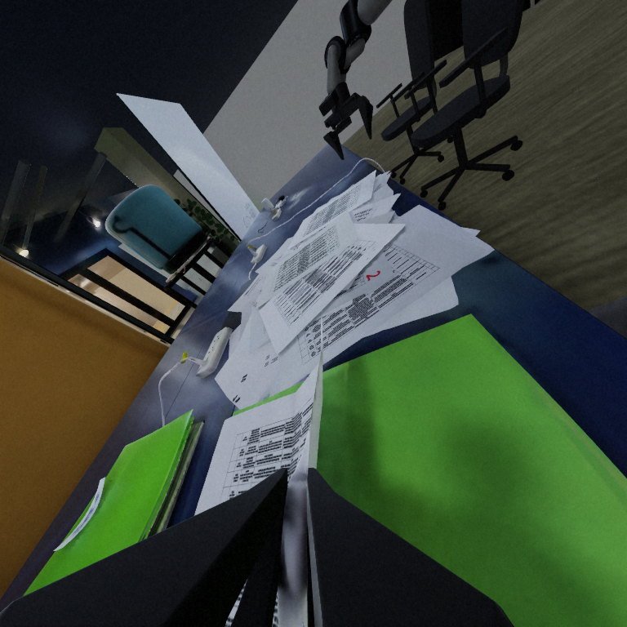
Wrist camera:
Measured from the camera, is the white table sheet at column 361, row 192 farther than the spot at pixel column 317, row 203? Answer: no
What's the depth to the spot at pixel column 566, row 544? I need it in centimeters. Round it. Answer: 11 centimeters
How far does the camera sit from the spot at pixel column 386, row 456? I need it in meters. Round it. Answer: 0.18 meters
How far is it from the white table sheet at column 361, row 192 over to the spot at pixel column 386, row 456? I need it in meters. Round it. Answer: 0.67 meters
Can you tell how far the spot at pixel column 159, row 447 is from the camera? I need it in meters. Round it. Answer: 0.38 meters
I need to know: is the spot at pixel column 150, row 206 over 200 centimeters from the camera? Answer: no
